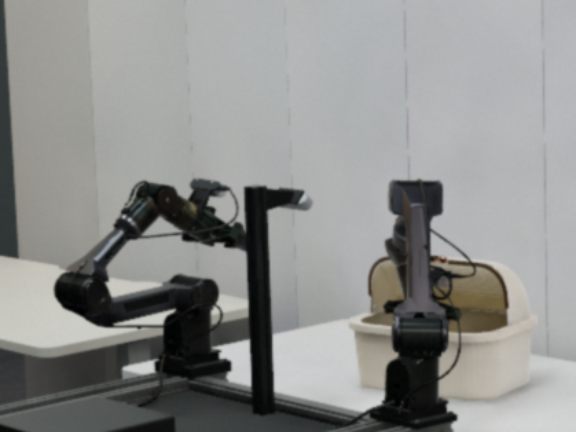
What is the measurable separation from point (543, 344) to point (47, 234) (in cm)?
187.0

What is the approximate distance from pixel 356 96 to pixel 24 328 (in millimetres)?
974

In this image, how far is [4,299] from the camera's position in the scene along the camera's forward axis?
17.104ft

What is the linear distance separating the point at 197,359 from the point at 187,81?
134.8 cm

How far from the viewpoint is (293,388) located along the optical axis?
161.47 inches

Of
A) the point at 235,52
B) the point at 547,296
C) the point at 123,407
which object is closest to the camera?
the point at 123,407

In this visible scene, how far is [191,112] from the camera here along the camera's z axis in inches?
203.99

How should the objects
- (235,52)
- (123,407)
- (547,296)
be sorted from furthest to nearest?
(235,52) → (547,296) → (123,407)

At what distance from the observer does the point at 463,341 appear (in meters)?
3.903

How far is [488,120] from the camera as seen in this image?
14.450ft

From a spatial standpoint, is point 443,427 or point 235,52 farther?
point 235,52

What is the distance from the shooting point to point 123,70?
5.381 m

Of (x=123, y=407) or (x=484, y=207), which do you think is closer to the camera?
(x=123, y=407)

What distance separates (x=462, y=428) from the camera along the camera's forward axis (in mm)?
3737

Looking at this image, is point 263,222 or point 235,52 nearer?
point 263,222

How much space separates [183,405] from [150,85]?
1.626 metres

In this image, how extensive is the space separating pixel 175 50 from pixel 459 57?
1.014 m

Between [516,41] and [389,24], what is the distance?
381 millimetres

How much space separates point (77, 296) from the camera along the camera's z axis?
377.8cm

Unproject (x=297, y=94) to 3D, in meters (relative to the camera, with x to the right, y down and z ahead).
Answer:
(0.023, -0.294, 4.853)

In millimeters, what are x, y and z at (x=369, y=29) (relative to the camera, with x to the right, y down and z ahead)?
(187, -430, 4645)

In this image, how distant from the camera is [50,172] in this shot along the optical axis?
224.15 inches

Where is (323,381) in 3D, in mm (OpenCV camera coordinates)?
(74, 343, 4154)
